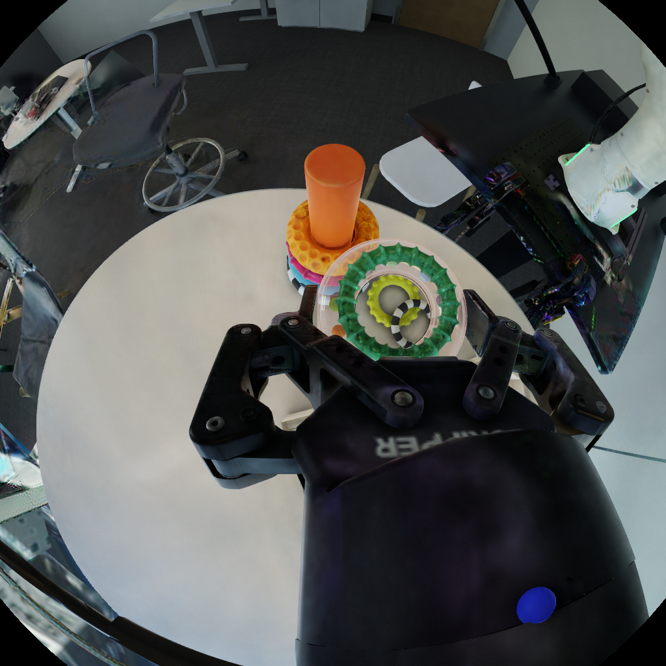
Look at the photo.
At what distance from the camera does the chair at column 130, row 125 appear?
772 mm, roughly.
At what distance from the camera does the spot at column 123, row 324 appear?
344 mm, roughly.
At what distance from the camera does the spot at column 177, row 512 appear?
311 mm, roughly.
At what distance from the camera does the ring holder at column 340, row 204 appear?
187 mm, roughly.
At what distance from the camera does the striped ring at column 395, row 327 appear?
330 mm, roughly.
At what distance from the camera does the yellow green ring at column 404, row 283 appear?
347 mm, roughly.
